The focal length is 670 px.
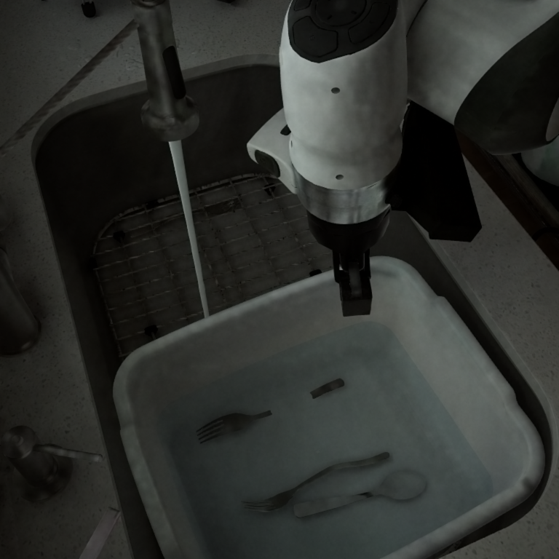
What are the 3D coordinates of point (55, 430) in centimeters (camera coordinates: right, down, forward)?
(-21.0, 14.2, 63.0)

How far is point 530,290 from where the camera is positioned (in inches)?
27.93

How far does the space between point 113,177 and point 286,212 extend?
0.280 metres

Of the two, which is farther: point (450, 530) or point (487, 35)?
point (450, 530)

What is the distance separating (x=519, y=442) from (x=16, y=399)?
49.7 cm

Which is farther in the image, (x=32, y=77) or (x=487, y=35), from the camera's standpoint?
(x=32, y=77)

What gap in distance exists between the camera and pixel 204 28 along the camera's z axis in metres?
1.004

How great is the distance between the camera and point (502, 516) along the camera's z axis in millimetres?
759

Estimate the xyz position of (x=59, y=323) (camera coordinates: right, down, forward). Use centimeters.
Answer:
(-23.0, 4.6, 70.1)

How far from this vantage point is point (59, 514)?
584 mm

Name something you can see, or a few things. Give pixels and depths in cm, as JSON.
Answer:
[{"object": "metal sink grid", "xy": [121, 235], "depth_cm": 104.8}, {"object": "tap spout", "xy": [167, 91], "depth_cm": 58.4}]

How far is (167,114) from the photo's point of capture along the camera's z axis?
1.977 feet

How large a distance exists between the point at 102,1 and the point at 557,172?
2.418 ft

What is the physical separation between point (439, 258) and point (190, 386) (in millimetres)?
324

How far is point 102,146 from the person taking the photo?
992 mm

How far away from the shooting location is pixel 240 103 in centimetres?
103.0

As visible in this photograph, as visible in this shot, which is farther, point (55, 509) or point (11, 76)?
point (11, 76)

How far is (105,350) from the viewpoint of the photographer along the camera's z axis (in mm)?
916
